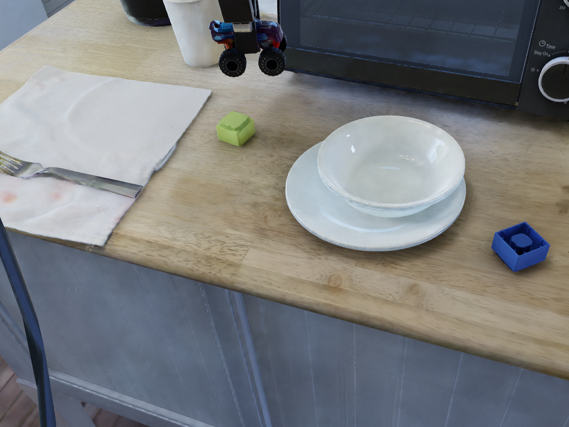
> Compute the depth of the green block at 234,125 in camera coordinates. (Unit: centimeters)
The picture puts the green block at 234,125 at a depth of 62.6 centimeters.
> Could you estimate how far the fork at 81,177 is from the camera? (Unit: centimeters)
The fork at 81,177 lies at roughly 60.3 centimeters from the camera.
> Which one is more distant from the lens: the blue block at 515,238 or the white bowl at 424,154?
Of the blue block at 515,238 and the white bowl at 424,154, the camera is farther from the white bowl.
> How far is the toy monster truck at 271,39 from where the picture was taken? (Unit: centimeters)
Looking through the camera, the toy monster truck at 271,39 is about 55.4 centimeters away.
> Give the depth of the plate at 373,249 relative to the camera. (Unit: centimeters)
The distance between the camera and the plate at 373,249 comes out to 48.3 centimeters.
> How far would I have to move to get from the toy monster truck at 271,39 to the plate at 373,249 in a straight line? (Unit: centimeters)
The direct distance between the toy monster truck at 271,39 and the plate at 373,249 works out to 23.4 centimeters.
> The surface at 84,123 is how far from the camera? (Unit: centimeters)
From where the picture was taken, the surface at 84,123 is about 69.4 centimeters away.
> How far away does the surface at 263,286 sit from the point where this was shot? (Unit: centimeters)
The distance between the camera and the surface at 263,286 comes out to 49.3 centimeters.
